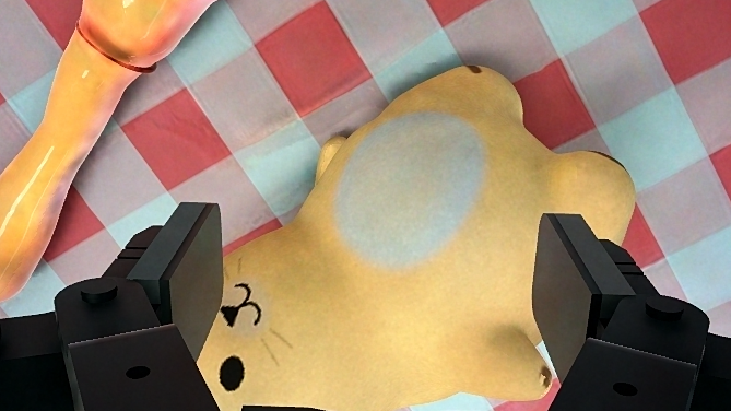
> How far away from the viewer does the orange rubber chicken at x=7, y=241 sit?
37.3cm
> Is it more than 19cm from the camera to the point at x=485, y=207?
Yes
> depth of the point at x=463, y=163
29.2cm
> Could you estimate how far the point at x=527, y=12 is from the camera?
36.3cm
